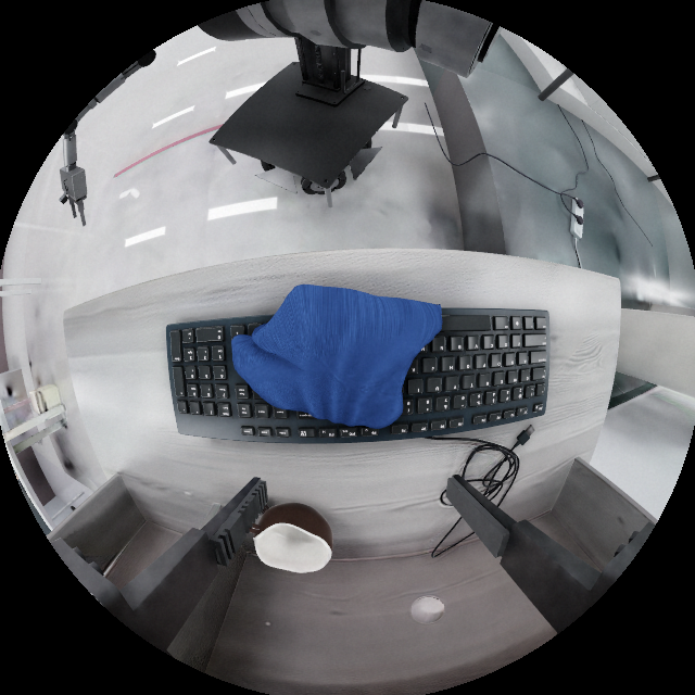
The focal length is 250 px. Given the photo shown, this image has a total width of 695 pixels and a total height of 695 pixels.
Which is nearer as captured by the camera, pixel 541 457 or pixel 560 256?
pixel 541 457

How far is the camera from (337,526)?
0.287 metres

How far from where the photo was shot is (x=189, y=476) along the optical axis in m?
0.275

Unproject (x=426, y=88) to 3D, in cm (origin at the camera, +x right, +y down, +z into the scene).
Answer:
(42.5, -139.7, 73.7)

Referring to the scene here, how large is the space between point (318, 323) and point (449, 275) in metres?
0.142

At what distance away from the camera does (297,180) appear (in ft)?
2.802

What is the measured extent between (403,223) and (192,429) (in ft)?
3.206

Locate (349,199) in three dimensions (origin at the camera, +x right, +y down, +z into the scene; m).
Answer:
(0.007, -0.602, 0.872)

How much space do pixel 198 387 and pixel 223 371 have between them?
0.039 meters

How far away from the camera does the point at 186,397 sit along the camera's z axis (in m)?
0.229

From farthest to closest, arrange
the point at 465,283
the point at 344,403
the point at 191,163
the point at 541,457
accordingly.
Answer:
the point at 191,163 > the point at 541,457 > the point at 465,283 > the point at 344,403

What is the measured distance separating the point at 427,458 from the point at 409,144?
1.202 meters

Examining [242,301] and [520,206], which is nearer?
[242,301]

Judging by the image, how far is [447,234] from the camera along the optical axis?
2.938 ft

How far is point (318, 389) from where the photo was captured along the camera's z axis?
21.1 centimetres

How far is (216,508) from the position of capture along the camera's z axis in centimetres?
27.2

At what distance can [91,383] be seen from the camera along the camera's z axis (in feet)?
0.827
